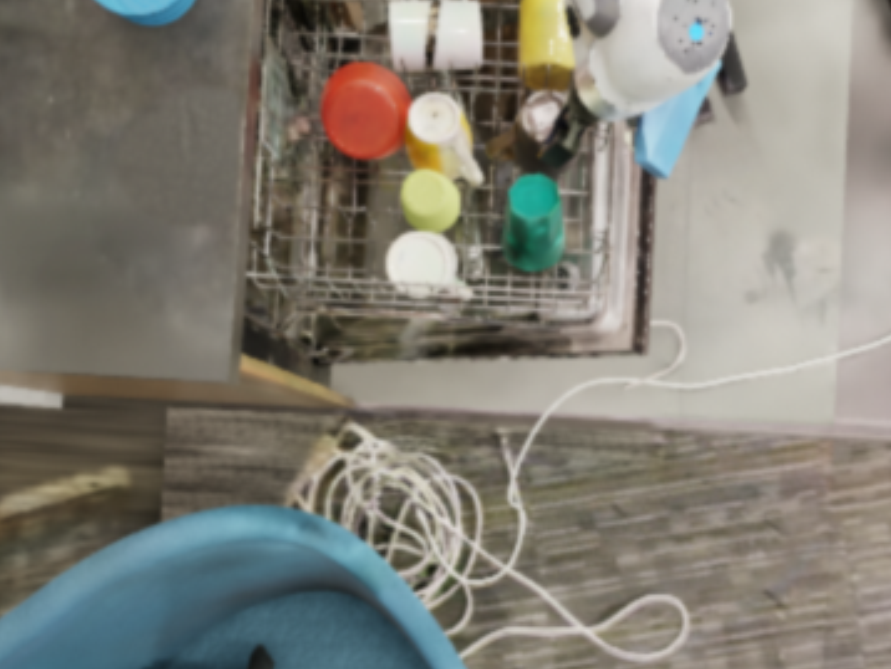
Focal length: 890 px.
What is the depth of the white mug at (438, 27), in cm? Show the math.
Real span ≈ 11.5 cm
Endpoints: (388, 27), (479, 27)
Span in pixels = 479 − 388 = 91 px
Depth = focal length × real span / span in pixels = 890 × 11.5 / 91 = 112.5 cm
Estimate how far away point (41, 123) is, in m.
0.942
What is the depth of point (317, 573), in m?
1.275
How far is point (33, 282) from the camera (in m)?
0.938
